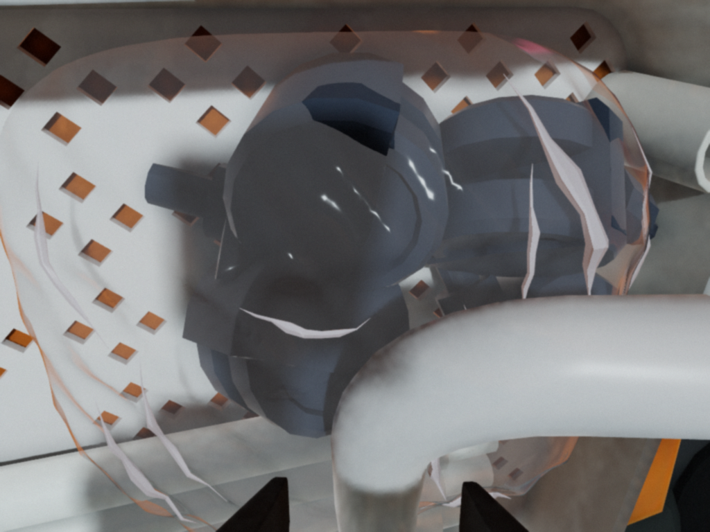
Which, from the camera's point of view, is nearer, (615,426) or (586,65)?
(615,426)

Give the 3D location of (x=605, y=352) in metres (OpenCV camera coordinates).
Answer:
(0.034, 0.012, 0.068)

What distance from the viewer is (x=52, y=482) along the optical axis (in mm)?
135

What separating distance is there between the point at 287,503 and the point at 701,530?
14.97 inches

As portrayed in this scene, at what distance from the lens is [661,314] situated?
0.070 meters

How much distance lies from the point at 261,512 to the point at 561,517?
0.169m

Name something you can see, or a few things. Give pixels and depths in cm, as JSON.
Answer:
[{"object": "pale curved tube", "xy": [406, 424], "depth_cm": 7.8}]

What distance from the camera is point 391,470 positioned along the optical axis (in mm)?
86

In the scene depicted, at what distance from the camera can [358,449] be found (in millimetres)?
87

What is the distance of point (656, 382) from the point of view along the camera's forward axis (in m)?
0.067

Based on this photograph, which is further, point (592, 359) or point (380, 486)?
point (380, 486)

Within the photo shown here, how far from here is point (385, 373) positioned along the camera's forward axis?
0.082 metres

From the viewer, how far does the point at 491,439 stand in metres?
0.077

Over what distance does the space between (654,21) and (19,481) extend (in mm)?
204

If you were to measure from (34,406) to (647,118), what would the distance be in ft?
0.582

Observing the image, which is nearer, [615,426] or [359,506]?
[615,426]

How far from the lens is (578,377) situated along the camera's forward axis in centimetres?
6.8

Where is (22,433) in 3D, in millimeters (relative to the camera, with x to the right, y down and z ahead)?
(-94, 47, 141)
